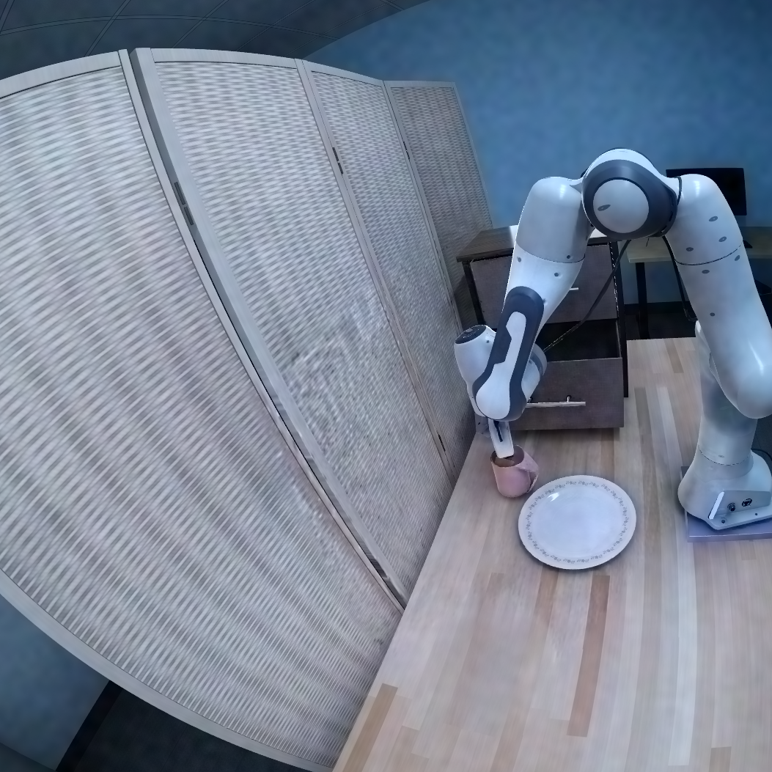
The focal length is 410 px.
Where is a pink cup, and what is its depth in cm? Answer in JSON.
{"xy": [517, 477], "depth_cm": 89.9}
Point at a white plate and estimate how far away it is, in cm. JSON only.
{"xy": [605, 515], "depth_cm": 80.4}
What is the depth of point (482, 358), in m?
0.77
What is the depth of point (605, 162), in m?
0.40
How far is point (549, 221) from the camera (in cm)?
50.7
